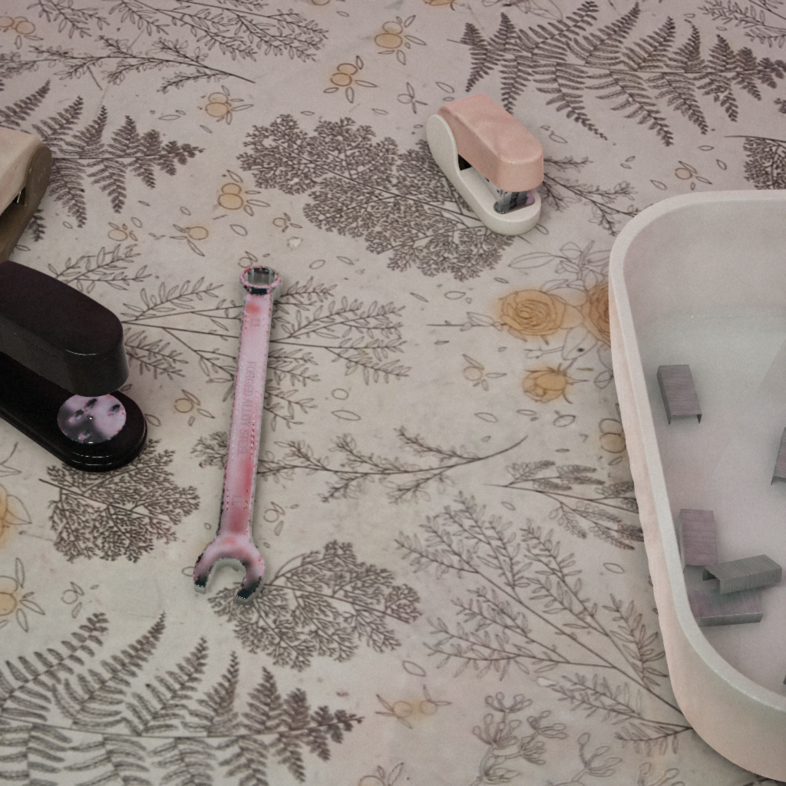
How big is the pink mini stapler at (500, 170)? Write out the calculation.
Real span ≈ 6.5 cm
Endpoints: (448, 102), (538, 218)
Span in pixels = √((538 - 448)² + (218 - 102)²) = 147 px
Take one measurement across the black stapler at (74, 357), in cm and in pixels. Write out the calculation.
Real span ≈ 7.1 cm
Endpoints: (74, 288), (74, 468)
Span in pixels = 468 - 288 = 180 px
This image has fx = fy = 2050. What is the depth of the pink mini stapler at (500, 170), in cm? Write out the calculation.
Distance from the camera = focal length · real span / span in pixels = 2050 · 6.5 / 147 = 90.6 cm
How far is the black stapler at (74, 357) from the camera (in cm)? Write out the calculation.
Distance from the camera = focal length · real span / span in pixels = 2050 · 7.1 / 180 = 80.9 cm
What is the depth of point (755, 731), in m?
0.679
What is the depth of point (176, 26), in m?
0.969
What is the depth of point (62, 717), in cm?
71.9
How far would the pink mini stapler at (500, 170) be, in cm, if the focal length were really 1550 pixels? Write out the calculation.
Distance from the camera = focal length · real span / span in pixels = 1550 · 6.5 / 147 = 68.5 cm
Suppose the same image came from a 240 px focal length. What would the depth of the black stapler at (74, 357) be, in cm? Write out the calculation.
Distance from the camera = focal length · real span / span in pixels = 240 · 7.1 / 180 = 9.5 cm
